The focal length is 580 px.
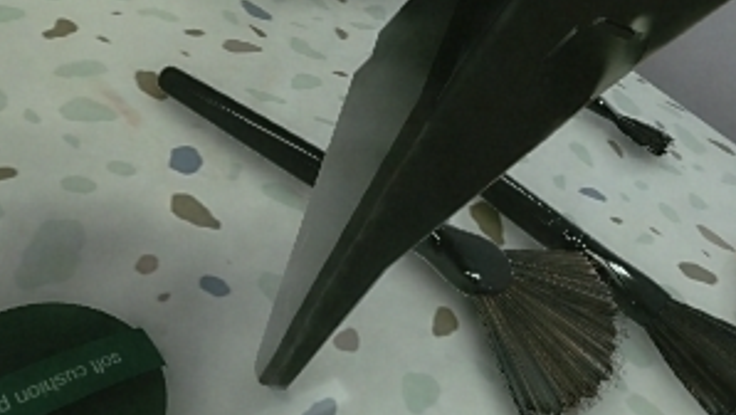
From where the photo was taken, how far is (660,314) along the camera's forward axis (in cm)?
22.9

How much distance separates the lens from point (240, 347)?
6.09 inches

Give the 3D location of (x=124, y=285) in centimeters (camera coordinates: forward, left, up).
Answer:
(15.3, 6.9, -2.2)

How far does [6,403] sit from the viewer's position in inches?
4.24

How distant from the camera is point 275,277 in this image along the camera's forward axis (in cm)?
17.8

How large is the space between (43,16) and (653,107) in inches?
15.07

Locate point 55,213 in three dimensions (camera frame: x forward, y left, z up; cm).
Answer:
(16.0, 9.4, -0.2)

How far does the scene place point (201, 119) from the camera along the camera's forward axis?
0.725 ft

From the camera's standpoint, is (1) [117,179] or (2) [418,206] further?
(1) [117,179]

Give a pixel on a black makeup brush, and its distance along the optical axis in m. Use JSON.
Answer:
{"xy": [682, 334], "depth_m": 0.224}

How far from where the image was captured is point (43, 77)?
7.90 inches

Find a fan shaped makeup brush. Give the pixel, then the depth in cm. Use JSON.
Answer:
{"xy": [529, 324], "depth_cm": 19.7}

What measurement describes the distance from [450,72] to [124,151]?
150mm

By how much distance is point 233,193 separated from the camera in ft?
0.65

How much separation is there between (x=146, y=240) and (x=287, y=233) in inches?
1.89

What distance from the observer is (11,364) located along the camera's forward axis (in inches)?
4.62

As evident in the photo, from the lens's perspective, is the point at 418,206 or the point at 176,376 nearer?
the point at 418,206

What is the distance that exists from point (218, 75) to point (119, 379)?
0.521 feet
